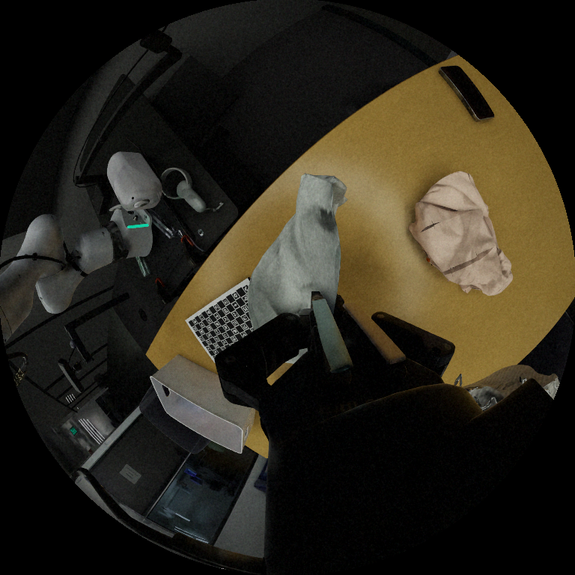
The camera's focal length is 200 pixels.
Q1. What's the spatial distance between the controller at x=183, y=190 and the headset at x=140, y=184?
A1. Approximately 15.9 centimetres

Q2. What's the depth of the headset at x=140, y=184 in this frame?
A2. Approximately 28.9 centimetres

Q3. What's the distance to the spot at x=265, y=295 from the camera position?
A3. Approximately 21.6 centimetres

Q4. Tell me the distance between the camera and the controller at x=183, y=190.
A4. Approximately 43.8 centimetres

